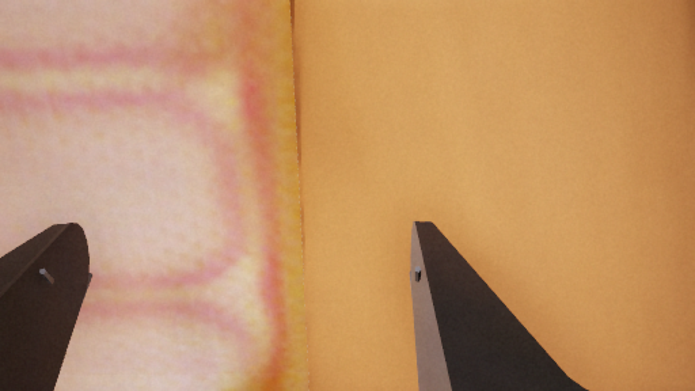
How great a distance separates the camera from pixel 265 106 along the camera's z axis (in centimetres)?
7.7

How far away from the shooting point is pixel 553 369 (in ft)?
0.14

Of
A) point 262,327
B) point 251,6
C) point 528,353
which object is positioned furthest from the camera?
point 262,327

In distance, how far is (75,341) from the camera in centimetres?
9.2

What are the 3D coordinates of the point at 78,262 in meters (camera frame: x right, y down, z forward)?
(-0.026, 0.006, 0.069)

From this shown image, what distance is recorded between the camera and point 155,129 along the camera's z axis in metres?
0.08

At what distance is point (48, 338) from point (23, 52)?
31 millimetres

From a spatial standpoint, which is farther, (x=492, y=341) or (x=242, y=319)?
(x=242, y=319)

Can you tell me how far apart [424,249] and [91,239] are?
0.143ft

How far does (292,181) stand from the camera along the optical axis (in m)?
0.08

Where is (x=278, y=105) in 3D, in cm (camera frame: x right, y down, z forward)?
(-0.7, -1.0, 7.7)

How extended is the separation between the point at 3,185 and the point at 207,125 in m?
0.03

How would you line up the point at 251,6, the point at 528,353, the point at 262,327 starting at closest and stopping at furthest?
the point at 528,353, the point at 251,6, the point at 262,327

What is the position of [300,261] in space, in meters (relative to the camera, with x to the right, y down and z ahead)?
(-0.006, 0.008, 0.087)

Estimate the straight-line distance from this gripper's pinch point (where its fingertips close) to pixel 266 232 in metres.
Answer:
0.01

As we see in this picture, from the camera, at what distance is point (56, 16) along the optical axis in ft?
0.23

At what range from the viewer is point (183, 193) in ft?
0.27

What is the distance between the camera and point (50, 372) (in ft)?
0.20

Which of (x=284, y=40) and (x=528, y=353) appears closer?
(x=528, y=353)

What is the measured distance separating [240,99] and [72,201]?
0.02 meters

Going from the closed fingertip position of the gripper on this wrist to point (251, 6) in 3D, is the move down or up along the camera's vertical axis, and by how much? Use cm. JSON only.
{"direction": "up", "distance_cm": 2.5}

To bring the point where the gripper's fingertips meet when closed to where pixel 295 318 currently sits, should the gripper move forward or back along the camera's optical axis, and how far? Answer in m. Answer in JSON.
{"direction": "forward", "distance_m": 0.019}

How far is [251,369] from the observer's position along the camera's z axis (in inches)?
3.75

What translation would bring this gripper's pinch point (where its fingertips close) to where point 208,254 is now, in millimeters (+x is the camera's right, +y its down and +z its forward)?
(-7, 1, 14)

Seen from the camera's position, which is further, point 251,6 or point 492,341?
point 251,6

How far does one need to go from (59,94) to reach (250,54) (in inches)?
0.82
